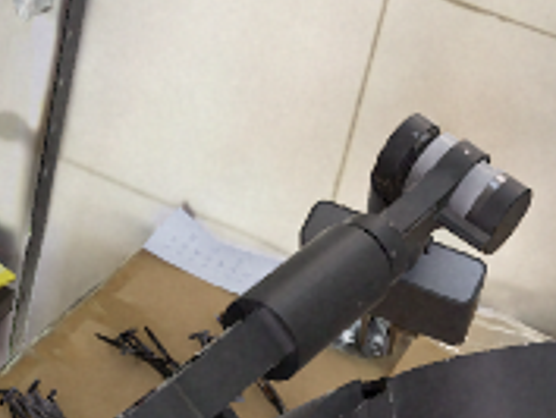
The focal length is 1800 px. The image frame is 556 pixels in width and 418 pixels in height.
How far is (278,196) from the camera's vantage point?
178.0 centimetres

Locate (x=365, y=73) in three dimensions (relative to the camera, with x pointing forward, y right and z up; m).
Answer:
(1.694, 0.083, 0.127)

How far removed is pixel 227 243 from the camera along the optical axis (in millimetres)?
1822

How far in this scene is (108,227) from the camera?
1.87 m

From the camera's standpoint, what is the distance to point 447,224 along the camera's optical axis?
4.041ft

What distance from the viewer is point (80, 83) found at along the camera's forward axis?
5.957ft

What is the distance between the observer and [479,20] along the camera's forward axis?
1.63 meters

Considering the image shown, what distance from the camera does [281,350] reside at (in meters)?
1.10

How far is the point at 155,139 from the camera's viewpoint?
71.17 inches

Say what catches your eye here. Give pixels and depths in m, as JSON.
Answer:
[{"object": "white handwritten note", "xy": [186, 243], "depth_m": 1.799}]

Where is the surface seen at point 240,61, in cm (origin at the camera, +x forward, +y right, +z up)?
(173.9, -3.6, 14.2)
